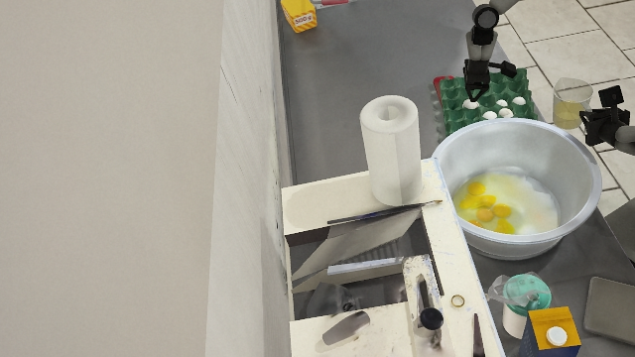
Question: Is point (426,197) out past 500 mm from the camera? Reply YES or NO.
Answer: YES

Question: how far away is the large white bowl at (495,179) from the camera in this shot
Answer: 1469 mm

Question: If you stretched a string from the white boxy machine at (392,316) straight to the clear plastic measuring cup at (568,117), how long would it be?
Answer: 826 mm

